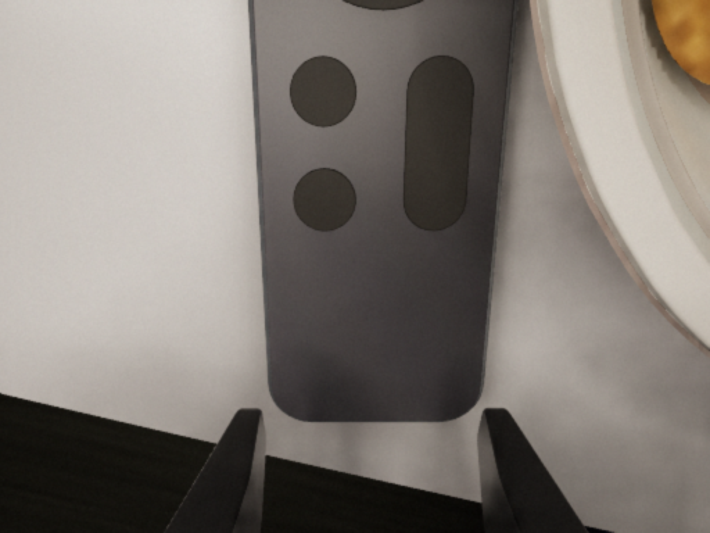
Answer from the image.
Input: Determine how far the end effector tips are from the dark grey remote. Use mm. Leave out the unit.
Output: 37
Input: In this image, how far are the gripper's fingertips from pixel <294, 183>? Use mm. Leave out the unit.
Output: 46
Input: How far are the tips of the gripper jaws from pixel <228, 124>? Use mm. Leave out the unit.
Output: 63
